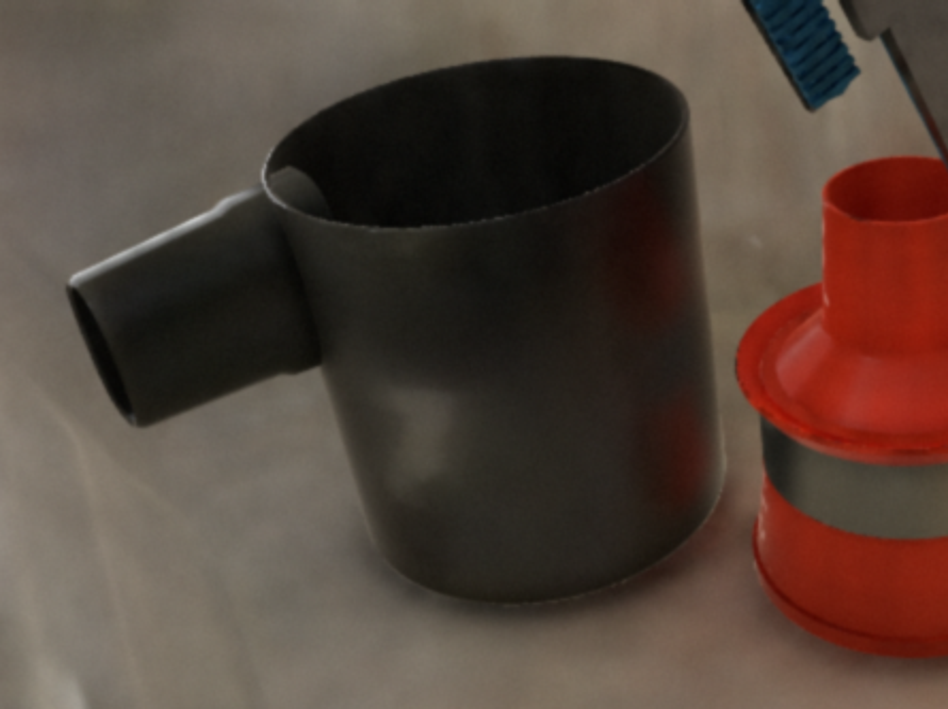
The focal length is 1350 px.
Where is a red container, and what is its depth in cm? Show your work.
Pixel: (932, 384)
Edges: (907, 155), (907, 657)
Size in the image = 657 - 155 = 502 px
Real size ≈ 15.2 cm
Depth = focal length × real size / size in the image = 1350 × 15.2 / 502 = 40.9 cm
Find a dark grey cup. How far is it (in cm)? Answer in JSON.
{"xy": [512, 252], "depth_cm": 37.9}
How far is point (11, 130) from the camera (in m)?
0.49
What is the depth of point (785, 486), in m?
0.41
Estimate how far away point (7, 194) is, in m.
0.50
